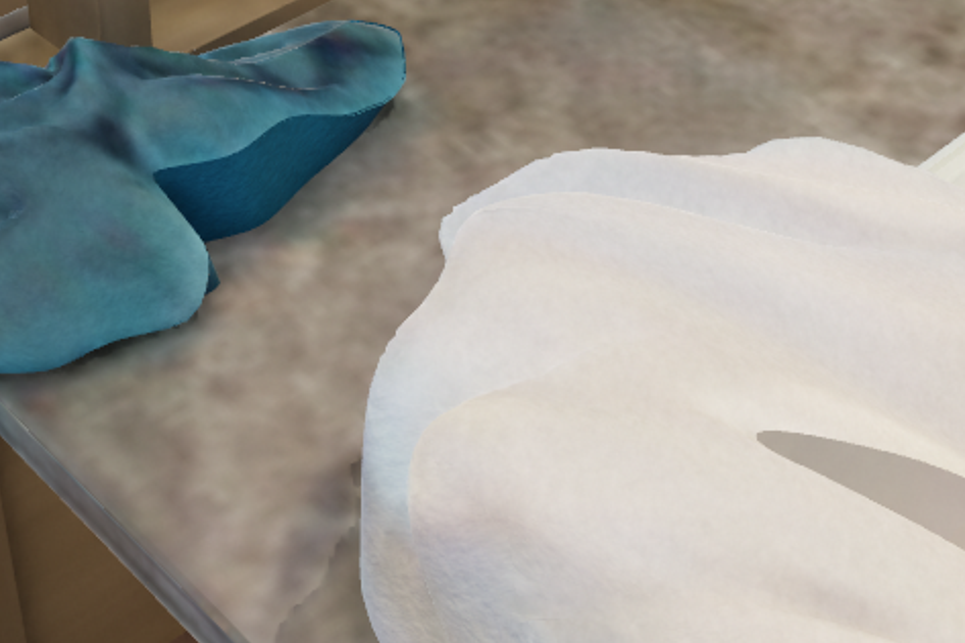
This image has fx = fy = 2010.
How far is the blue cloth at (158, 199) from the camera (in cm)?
58.5
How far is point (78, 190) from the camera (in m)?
0.566
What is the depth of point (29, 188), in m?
0.562
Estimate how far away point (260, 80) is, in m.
0.623
